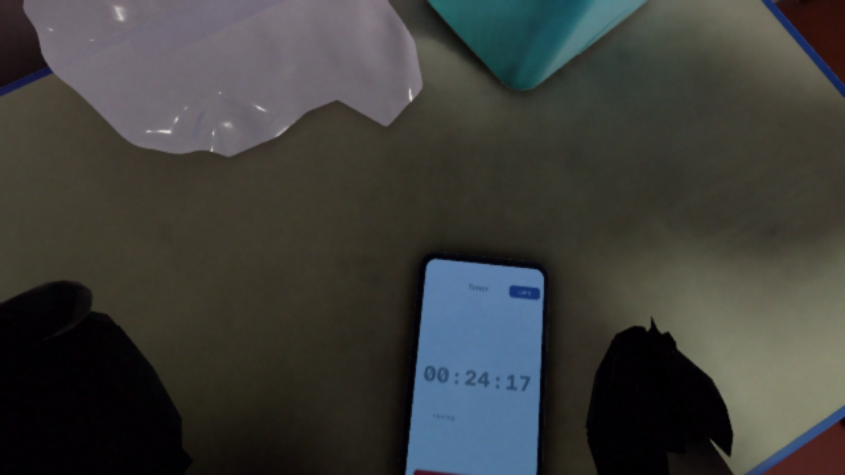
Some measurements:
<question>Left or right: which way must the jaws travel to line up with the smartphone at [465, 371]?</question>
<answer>Right</answer>
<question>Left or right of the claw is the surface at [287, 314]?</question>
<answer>Left</answer>
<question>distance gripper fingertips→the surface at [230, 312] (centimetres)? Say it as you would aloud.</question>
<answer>Fourteen centimetres</answer>
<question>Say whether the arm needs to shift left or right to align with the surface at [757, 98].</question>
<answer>Right</answer>
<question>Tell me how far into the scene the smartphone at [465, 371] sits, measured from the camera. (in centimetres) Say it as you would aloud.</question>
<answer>Seventeen centimetres</answer>
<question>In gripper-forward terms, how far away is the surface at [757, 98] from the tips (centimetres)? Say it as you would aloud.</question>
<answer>Sixteen centimetres</answer>
